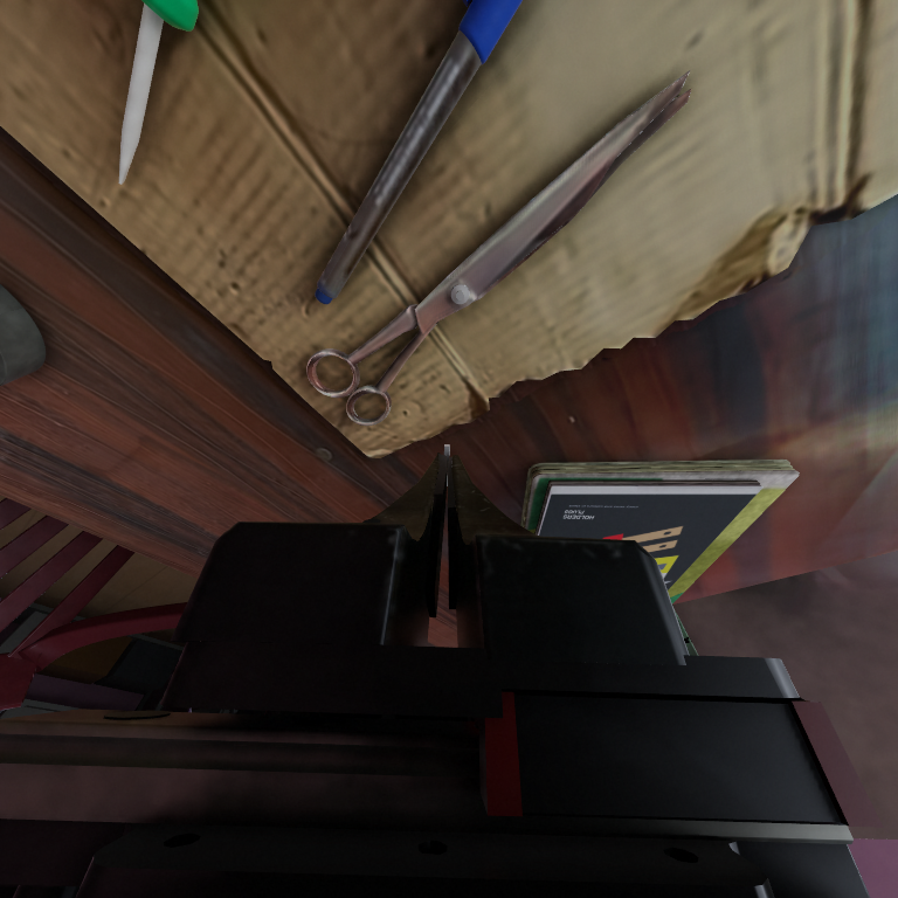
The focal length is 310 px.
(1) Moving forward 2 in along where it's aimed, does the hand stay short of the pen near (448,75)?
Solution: yes
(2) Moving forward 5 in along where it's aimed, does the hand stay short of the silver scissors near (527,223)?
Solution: no
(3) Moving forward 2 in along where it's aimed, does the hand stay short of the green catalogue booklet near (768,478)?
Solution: no
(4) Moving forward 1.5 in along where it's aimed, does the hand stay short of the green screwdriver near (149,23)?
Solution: yes
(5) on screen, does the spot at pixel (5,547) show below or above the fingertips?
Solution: below
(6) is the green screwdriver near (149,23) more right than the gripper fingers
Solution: no
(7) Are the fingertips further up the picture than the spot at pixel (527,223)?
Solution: no
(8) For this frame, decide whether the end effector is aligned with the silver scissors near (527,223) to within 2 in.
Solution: no
